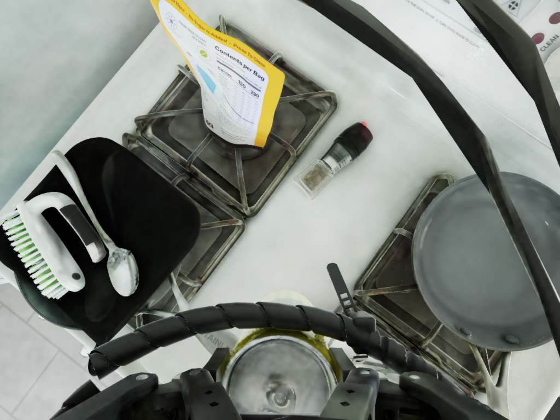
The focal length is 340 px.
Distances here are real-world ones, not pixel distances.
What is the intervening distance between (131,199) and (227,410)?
1.015ft

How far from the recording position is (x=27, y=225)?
332 mm

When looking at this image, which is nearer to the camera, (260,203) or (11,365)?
(260,203)

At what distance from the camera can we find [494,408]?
35.1 centimetres

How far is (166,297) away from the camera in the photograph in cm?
49.1

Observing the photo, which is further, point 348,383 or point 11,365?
point 11,365

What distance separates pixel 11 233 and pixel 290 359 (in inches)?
12.95

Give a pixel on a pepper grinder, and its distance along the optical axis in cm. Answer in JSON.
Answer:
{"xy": [347, 139], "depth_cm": 44.6}

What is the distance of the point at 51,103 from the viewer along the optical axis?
1.564 ft

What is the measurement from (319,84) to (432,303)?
33.8cm

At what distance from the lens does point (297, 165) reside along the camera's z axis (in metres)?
0.485

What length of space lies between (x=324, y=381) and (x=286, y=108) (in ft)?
1.427

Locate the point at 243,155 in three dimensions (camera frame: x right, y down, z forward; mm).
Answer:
(-55, -83, 511)

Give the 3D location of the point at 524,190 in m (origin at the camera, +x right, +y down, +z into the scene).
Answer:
(0.300, -0.024, 0.412)

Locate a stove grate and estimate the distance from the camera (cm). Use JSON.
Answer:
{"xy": [190, 172], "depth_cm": 48.4}

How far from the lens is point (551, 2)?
0.855 feet

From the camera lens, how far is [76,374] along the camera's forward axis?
1340 millimetres

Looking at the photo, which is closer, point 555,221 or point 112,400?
point 112,400

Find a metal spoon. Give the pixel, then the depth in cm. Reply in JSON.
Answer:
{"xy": [124, 283], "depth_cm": 34.7}

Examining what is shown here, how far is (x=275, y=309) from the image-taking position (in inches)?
6.10
